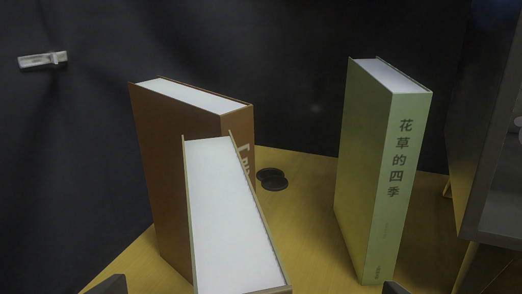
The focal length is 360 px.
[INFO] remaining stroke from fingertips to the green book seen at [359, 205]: 33 cm.
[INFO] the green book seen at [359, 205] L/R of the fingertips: Right.
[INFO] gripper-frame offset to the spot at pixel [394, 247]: Right 17 cm, down 21 cm and forward 29 cm.
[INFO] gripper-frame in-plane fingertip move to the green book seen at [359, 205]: Right 13 cm and down 17 cm.
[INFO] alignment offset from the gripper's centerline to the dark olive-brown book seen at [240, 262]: Left 1 cm and down 3 cm.
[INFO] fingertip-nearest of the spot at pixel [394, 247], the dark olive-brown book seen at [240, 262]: The dark olive-brown book seen at [240, 262].
